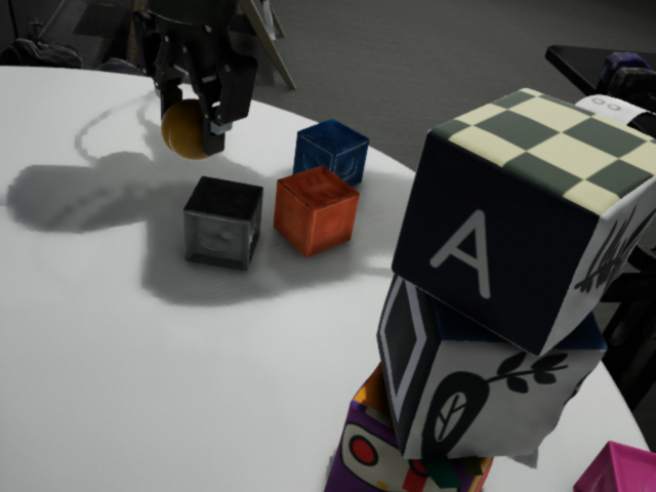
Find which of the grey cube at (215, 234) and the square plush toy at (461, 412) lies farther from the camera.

the grey cube

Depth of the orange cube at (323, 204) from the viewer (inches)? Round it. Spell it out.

twenty inches

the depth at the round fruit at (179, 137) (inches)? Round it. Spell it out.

twenty-one inches

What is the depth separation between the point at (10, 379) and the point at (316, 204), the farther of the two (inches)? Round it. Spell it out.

five inches

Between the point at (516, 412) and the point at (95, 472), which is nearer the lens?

the point at (516, 412)

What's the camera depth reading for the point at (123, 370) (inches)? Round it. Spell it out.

sixteen inches

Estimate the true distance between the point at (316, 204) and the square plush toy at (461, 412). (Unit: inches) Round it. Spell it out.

eleven inches

